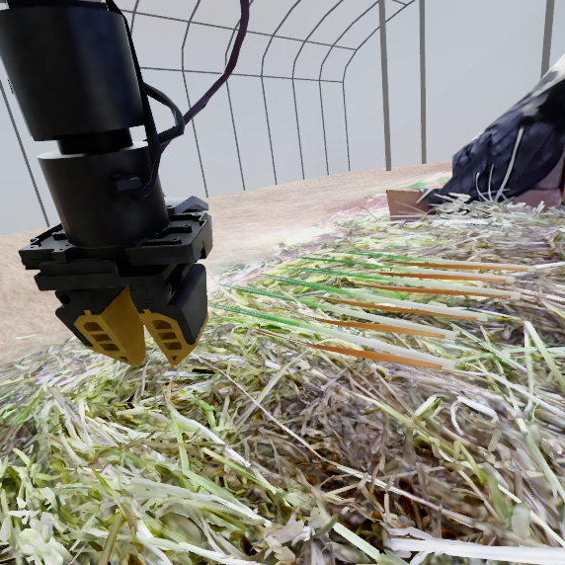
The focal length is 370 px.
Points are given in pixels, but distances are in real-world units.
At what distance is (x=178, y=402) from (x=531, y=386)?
45.9 centimetres

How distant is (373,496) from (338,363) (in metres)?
0.17

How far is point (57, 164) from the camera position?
0.596ft

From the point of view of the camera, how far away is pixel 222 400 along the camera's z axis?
0.47 meters

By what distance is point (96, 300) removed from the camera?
0.715 ft

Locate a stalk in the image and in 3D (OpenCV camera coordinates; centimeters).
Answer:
[470, 289], at (27.0, 1.1, 53.3)

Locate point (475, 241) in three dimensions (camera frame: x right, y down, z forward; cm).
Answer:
(38.9, -8.2, 75.0)

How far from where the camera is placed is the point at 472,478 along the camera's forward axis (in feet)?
0.97

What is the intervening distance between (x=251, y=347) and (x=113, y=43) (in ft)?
1.29

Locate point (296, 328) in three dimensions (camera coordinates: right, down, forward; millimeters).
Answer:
(20, 66, 527)

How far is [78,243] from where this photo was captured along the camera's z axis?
7.94 inches

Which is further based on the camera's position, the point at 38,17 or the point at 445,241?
the point at 445,241

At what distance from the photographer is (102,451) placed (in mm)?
379

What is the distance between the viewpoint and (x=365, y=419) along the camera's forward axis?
0.37 metres

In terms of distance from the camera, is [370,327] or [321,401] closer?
[321,401]

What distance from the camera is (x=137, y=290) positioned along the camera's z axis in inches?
8.02

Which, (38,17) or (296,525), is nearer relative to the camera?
(38,17)

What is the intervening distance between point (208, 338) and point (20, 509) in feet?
0.95
